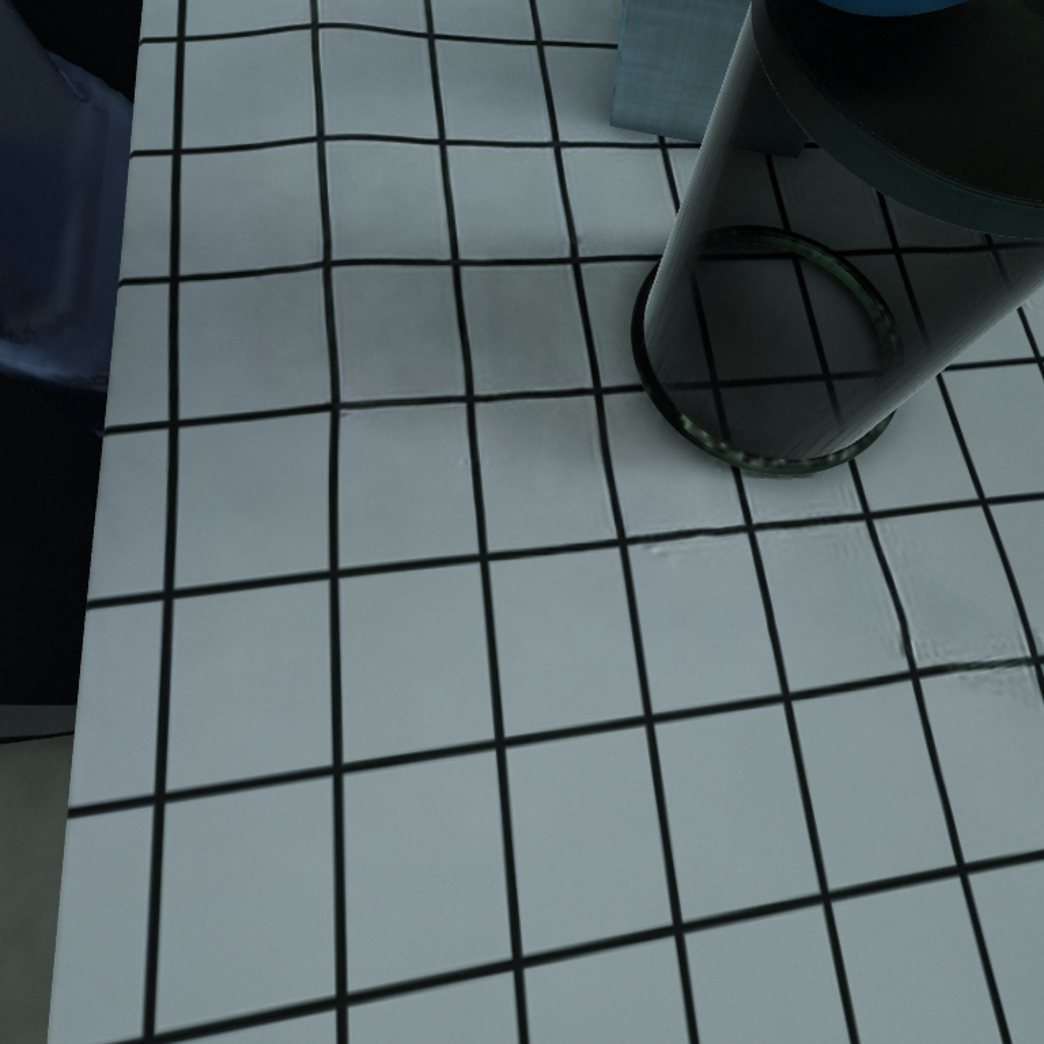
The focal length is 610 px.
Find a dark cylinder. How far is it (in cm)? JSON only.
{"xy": [938, 190], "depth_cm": 9.1}
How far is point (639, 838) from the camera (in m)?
0.152
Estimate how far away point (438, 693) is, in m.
0.156
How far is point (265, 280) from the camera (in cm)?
18.4
